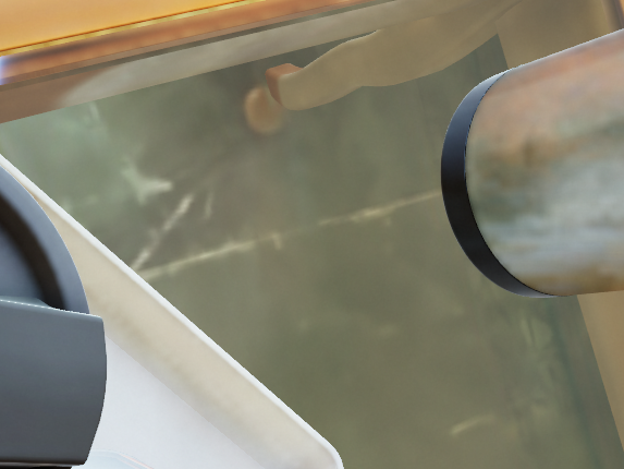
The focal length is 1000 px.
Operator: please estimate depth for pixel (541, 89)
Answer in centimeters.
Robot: It's about 39.9 cm away.
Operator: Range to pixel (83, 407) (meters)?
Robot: Its depth is about 0.194 m.
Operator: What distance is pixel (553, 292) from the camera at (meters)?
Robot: Approximately 0.439 m.
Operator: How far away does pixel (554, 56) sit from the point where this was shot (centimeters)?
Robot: About 41.8 cm.
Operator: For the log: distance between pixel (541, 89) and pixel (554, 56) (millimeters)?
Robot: The distance is about 27 mm.
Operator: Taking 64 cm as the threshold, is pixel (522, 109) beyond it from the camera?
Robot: nope
